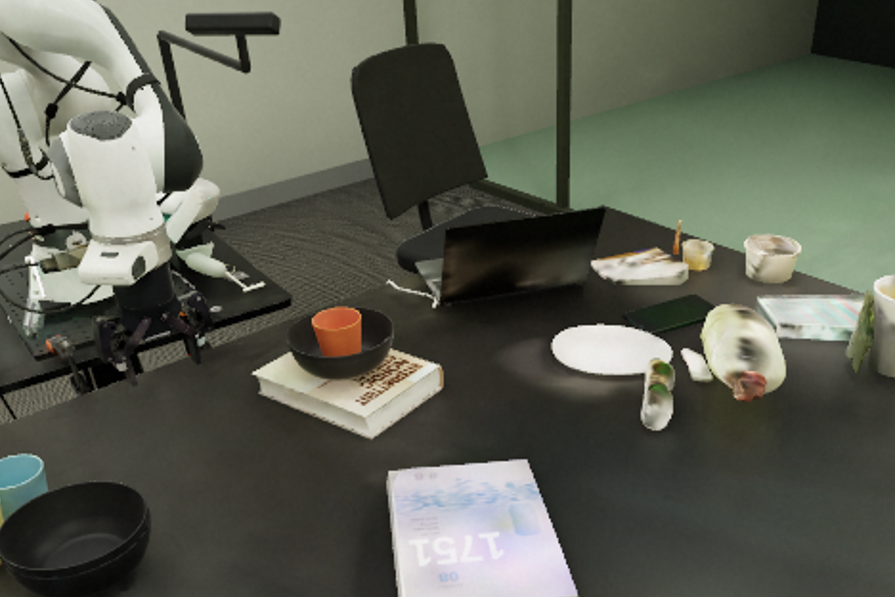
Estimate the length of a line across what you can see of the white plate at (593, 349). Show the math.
True span ≈ 20.9 cm
Edge pixels: (552, 350), (670, 350)
Apparent span = 670 − 552 = 118 px
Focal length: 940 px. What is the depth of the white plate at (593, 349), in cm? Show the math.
Distance = focal length × true span / apparent span = 940 × 20.9 / 118 = 166.5 cm
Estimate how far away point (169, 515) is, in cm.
128.0
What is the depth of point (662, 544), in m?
1.232
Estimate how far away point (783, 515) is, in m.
1.283
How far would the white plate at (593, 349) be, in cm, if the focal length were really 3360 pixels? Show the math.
Distance = focal length × true span / apparent span = 3360 × 20.9 / 118 = 595.1 cm
